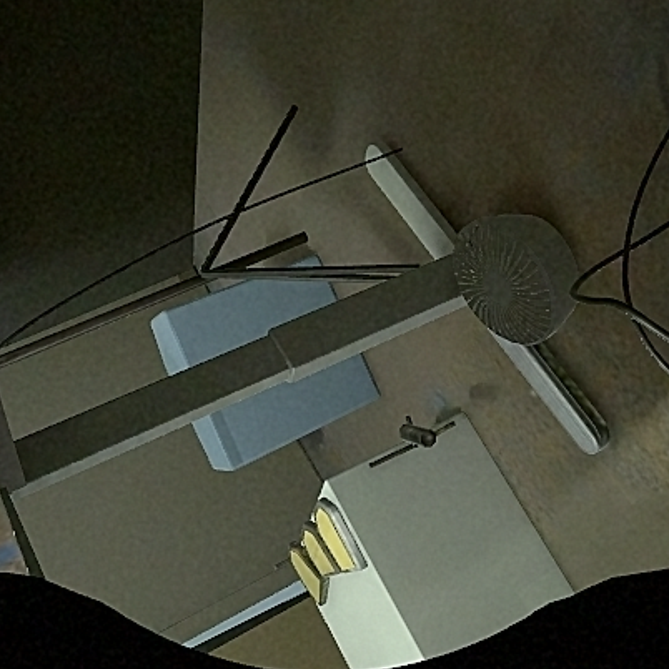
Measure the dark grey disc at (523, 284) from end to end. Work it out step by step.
Actual size ≈ 20.1 cm
Endpoints: (482, 216), (553, 334)
Size in the image = sqrt((553 - 482)^2 + (334 - 216)^2) = 138 px
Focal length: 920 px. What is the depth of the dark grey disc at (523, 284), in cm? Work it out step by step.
Distance from the camera = focal length * actual size / size in the image = 920 * 20.1 / 138 = 134.0 cm
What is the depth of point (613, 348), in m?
1.335
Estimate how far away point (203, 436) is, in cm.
202.4
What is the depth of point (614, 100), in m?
1.159
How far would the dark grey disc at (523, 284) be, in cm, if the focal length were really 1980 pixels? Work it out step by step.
Distance from the camera = focal length * actual size / size in the image = 1980 * 20.1 / 138 = 288.4 cm
